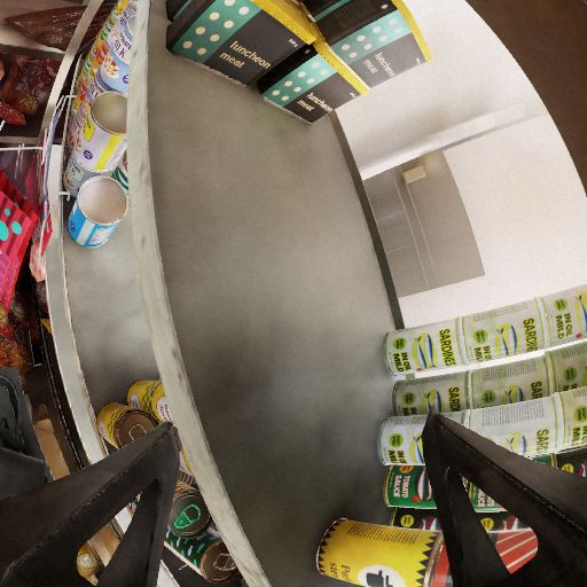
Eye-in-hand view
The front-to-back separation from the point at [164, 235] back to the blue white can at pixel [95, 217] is 0.160 m.
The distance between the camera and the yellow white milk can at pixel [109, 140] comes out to 0.264 m.
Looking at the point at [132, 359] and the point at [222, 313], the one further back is the point at [132, 359].
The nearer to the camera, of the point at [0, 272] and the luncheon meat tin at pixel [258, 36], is the luncheon meat tin at pixel [258, 36].
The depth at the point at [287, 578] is 0.137 m.
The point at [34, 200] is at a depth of 0.419 m.
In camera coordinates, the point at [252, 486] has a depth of 0.145 m.
